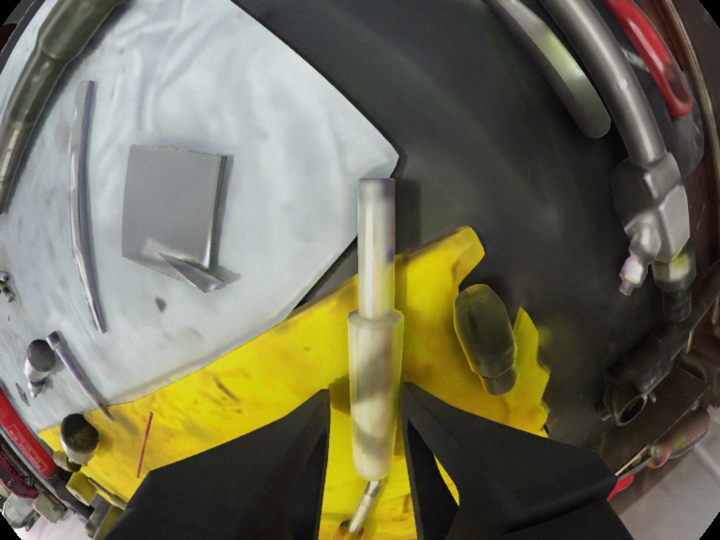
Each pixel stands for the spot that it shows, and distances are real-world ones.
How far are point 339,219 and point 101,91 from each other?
0.11 metres

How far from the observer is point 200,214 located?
81mm

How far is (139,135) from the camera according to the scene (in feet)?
0.24

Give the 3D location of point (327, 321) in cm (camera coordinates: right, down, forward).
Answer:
(-1.0, 1.6, 9.4)

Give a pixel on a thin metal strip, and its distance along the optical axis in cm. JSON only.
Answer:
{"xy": [81, 234], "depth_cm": 8.0}

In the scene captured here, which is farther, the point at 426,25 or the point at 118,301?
the point at 118,301

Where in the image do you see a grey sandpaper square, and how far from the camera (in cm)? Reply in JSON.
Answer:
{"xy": [153, 228], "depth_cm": 8.2}

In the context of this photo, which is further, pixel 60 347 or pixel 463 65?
pixel 60 347

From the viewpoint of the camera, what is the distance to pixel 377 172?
8.2cm

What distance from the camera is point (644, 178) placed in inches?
2.65

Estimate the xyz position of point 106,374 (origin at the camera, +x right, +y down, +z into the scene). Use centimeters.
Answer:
(-13.0, 5.4, 10.7)

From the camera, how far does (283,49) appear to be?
0.07 m

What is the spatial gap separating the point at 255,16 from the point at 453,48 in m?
0.07

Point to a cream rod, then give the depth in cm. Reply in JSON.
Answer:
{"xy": [382, 389], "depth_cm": 8.9}

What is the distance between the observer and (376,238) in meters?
0.08

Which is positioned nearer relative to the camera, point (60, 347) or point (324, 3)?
point (324, 3)

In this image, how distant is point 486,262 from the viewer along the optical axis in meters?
0.10

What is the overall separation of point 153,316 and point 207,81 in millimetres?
87

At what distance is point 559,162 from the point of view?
0.08 m

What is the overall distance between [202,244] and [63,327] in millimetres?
114
